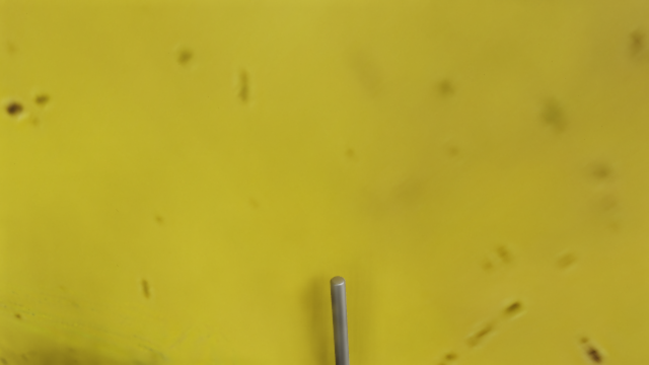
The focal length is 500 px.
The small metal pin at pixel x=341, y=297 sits 3.8 inches from the camera.
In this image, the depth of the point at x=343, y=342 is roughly 4.0 inches.
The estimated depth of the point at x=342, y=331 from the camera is 3.9 inches.
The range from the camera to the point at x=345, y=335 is 4.0 inches.
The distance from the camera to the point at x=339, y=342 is 4.0 inches.
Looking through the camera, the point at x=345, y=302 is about 3.8 inches away.
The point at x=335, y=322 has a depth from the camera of 3.9 inches.
